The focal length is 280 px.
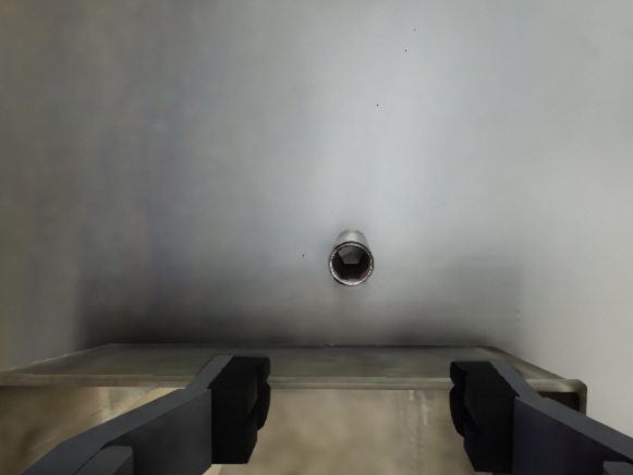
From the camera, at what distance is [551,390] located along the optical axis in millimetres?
97

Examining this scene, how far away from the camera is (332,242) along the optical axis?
6.06 inches

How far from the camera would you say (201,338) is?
17.2 cm

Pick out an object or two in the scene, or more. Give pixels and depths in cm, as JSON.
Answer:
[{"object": "single chrome socket", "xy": [351, 258], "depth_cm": 13.0}]

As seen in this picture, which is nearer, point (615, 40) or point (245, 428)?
point (245, 428)

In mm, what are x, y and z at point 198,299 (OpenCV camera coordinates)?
(-63, 33, 169)

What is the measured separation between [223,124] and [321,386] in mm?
136

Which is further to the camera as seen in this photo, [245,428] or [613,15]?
[613,15]

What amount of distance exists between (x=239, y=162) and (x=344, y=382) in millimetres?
119

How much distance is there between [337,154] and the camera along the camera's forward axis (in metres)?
0.147

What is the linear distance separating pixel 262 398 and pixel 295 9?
0.574ft

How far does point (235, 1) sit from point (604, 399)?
29.3cm

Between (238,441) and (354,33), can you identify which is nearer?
(238,441)

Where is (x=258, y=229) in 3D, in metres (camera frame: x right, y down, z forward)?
(-0.030, -0.006, 0.159)

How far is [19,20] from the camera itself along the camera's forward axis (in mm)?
165

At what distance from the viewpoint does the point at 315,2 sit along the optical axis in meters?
0.139

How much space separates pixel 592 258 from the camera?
134mm

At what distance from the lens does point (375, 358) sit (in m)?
0.134
